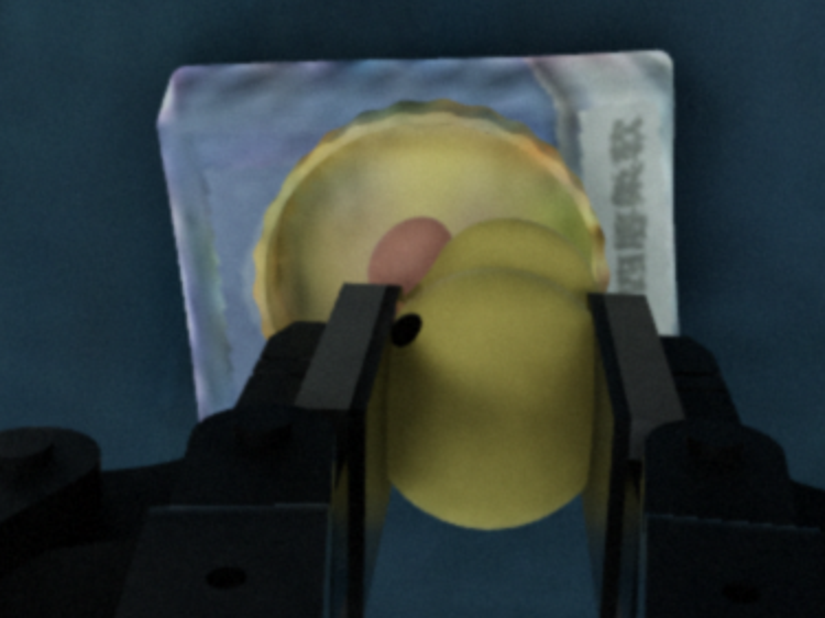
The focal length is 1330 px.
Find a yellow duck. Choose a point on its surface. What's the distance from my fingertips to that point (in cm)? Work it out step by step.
Where the fingertips would meet: at (491, 389), depth ~ 15.2 cm
Yellow duck: at (456, 344), depth ~ 13.8 cm
Forward = object depth - fingertip depth = 13.8 - 15.2 = -1.4 cm
Right of the fingertips ~ -0.3 cm
Down from the fingertips ~ -0.7 cm
Total distance = sqrt(forward**2 + right**2 + down**2) = sqrt((-1.4)**2 + (-0.3)**2 + (-0.7)**2) = 1.6 cm
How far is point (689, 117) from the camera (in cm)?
20.8
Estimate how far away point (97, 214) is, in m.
0.209
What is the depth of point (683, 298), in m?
0.217
